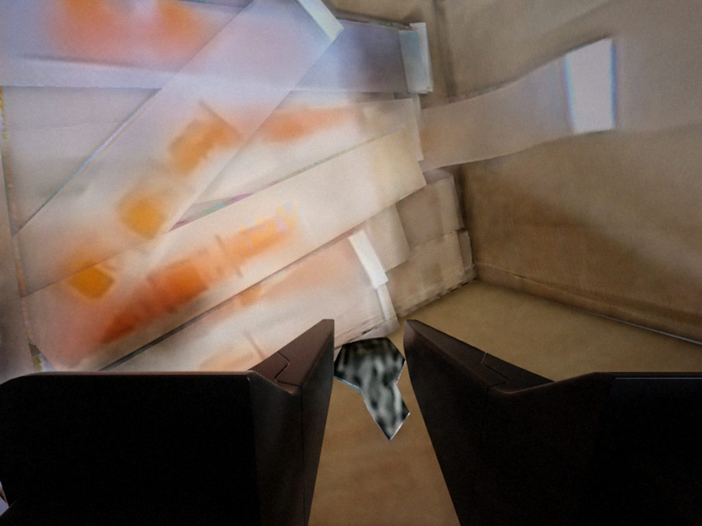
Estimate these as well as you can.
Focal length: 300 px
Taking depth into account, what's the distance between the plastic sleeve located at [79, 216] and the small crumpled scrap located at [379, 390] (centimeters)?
~16.0 centimetres.
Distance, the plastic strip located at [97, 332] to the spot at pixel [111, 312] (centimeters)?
~1.1 centimetres.
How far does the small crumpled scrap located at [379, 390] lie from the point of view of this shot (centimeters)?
~10.0 centimetres.
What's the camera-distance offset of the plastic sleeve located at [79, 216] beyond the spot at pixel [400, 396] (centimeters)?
~4.5 centimetres.
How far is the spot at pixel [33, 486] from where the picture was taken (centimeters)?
~3.5 centimetres.
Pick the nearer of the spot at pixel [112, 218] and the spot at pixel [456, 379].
The spot at pixel [456, 379].
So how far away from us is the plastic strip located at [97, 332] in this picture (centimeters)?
~14.9 centimetres.
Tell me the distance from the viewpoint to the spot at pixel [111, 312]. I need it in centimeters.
~15.1 centimetres.
